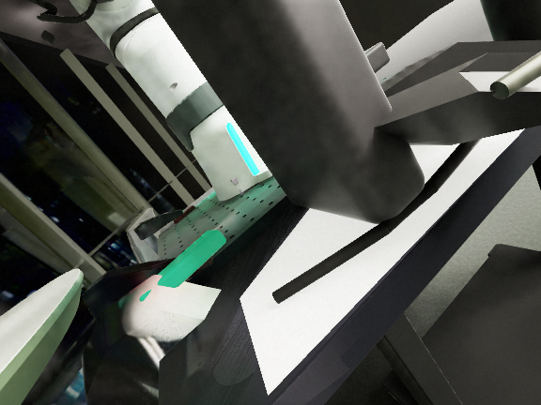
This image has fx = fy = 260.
* **the point at (239, 142) distance to camera:** 337 millimeters
* **the point at (222, 300) vs the point at (224, 144) closest:** The point at (222, 300)
* **sensor-to-point at (190, 321) distance:** 183 millimeters
* **closer: the point at (142, 78) or the point at (124, 344):** The point at (124, 344)
